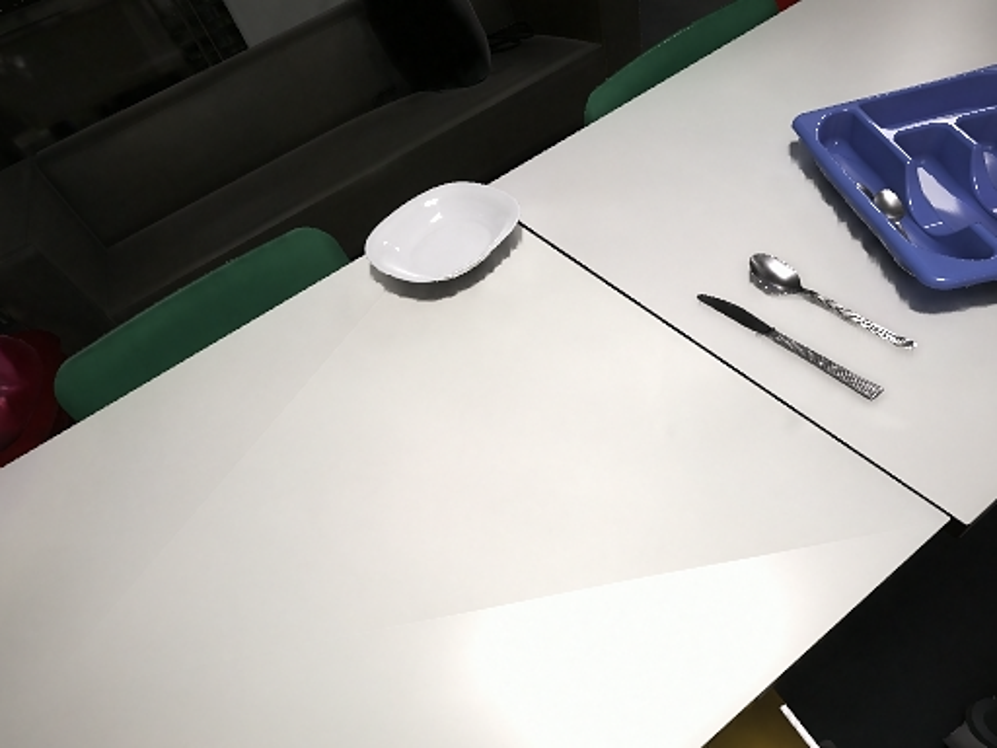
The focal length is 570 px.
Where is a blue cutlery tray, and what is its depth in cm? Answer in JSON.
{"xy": [920, 131], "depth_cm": 67.8}
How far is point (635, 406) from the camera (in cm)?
58.1
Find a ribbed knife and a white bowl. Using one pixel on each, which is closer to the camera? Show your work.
Ribbed knife: at (809, 355), depth ~ 56.3 cm
White bowl: at (415, 230), depth ~ 87.2 cm
Comparison: 56.3 < 87.2
Closer: ribbed knife
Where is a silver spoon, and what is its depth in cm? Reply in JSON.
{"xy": [779, 281], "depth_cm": 63.8}
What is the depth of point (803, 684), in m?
1.007
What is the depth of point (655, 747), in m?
0.396
